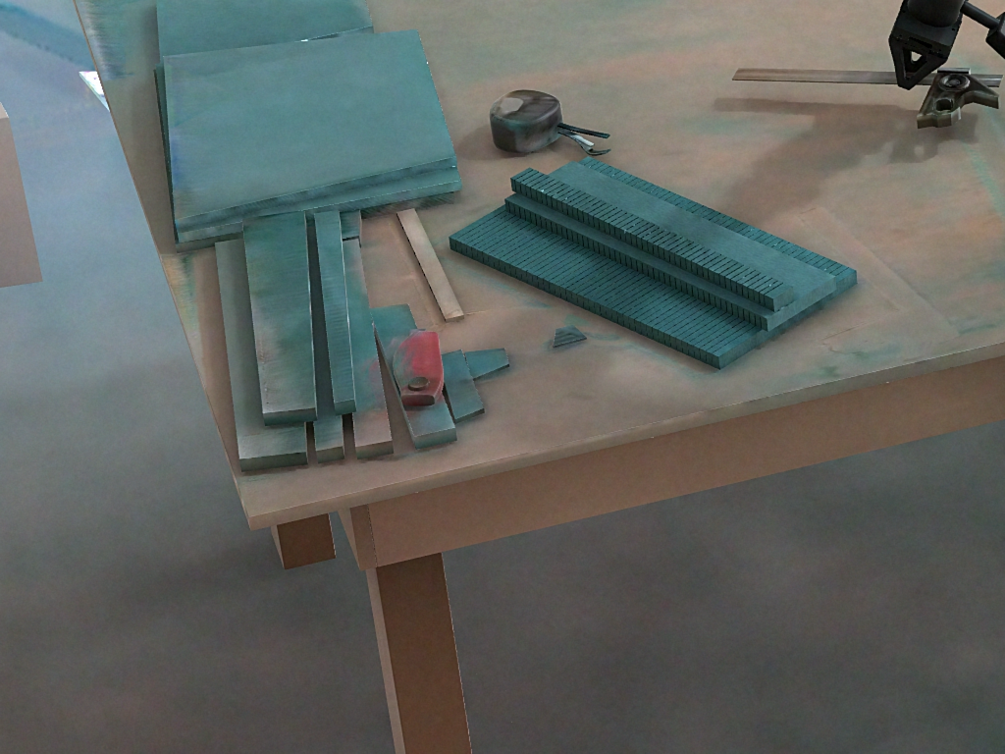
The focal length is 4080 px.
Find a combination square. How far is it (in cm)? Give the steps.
Pixel: (953, 92)
Endpoints: (924, 98), (999, 96)
Size in pixels = √((999 - 924)² + (98 - 96)²) = 75 px
Physical size ≈ 8.1 cm
Distance from the camera = focal length · physical size / size in pixels = 4080 · 8.1 / 75 = 440.6 cm
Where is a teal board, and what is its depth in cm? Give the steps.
Pixel: (265, 151)
Endpoints: (169, 142), (433, 83)
Size in pixels = √((433 - 169)² + (142 - 83)²) = 271 px
Physical size ≈ 30.6 cm
Distance from the camera = focal length · physical size / size in pixels = 4080 · 30.6 / 271 = 460.7 cm
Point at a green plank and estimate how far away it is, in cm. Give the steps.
Pixel: (280, 376)
Endpoints: (253, 321), (310, 315)
Size in pixels = √((310 - 253)² + (321 - 315)²) = 57 px
Physical size ≈ 6.0 cm
Distance from the camera = focal length · physical size / size in pixels = 4080 · 6.0 / 57 = 429.5 cm
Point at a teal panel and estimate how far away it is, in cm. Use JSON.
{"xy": [623, 194], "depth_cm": 437.0}
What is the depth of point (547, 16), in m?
4.804
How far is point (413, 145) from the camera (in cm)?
450.4
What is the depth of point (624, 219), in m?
4.296
